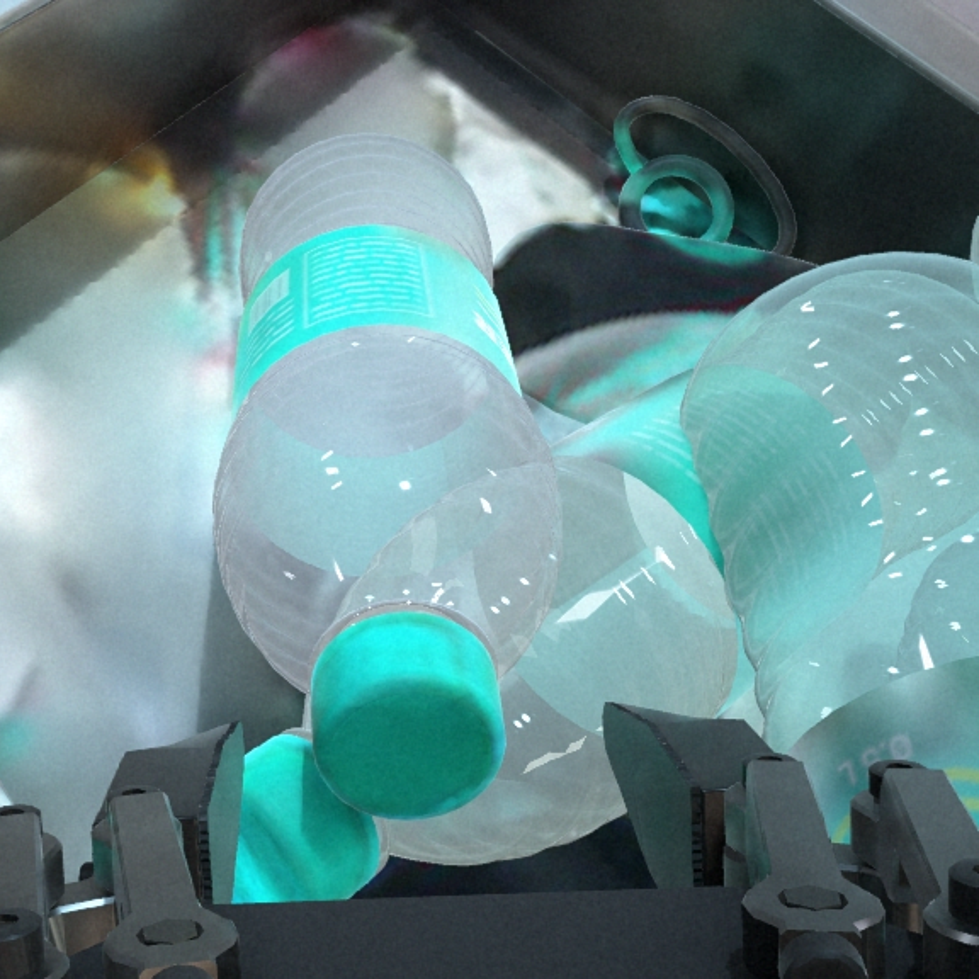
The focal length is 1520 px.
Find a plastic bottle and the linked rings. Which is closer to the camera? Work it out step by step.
Plastic bottle: at (371, 237), depth ≈ 33.8 cm
Linked rings: at (621, 130), depth ≈ 48.2 cm
Comparison: 33.8 < 48.2
Answer: plastic bottle
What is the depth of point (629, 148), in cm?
48.1
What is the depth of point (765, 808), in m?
0.14
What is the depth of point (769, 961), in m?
0.12
